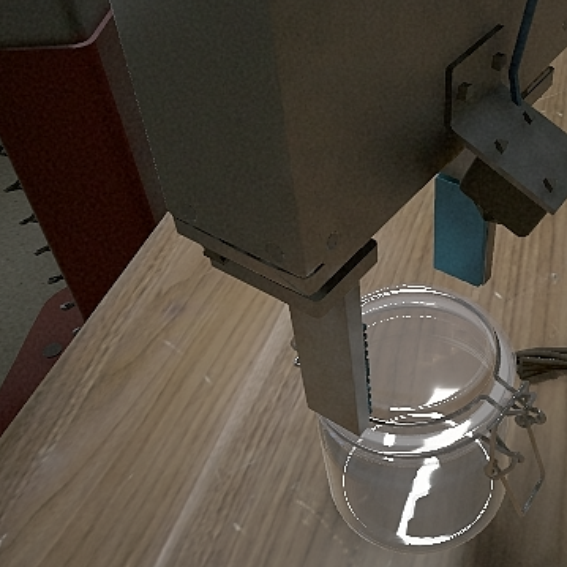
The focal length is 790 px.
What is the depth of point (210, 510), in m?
0.349
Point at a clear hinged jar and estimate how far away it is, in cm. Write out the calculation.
Position in the image: (387, 490)
Endpoints: (404, 282), (456, 546)
Apparent span = sqrt((456 - 404)^2 + (546 - 282)^2) = 269 px
Actual span: about 10.9 cm
Distance = focal length * actual span / apparent span = 790 * 10.9 / 269 = 32.0 cm
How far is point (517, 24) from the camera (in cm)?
21.9
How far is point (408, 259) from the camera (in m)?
0.466
